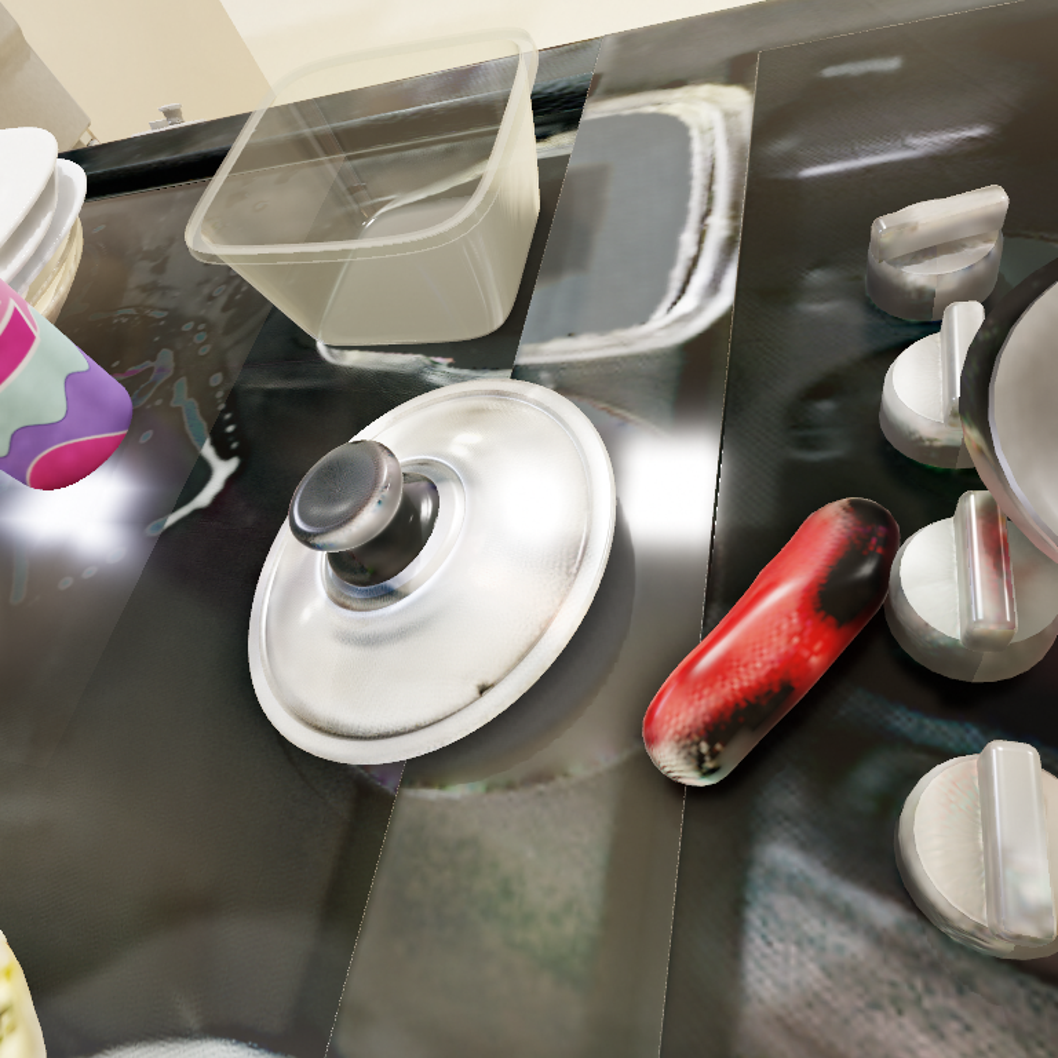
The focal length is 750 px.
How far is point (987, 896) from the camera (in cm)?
15.2
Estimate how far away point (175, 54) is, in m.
2.023
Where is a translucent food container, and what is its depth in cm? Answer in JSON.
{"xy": [440, 236], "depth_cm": 28.1}
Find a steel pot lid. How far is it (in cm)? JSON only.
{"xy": [478, 540], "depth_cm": 23.8}
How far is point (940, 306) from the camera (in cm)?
24.4
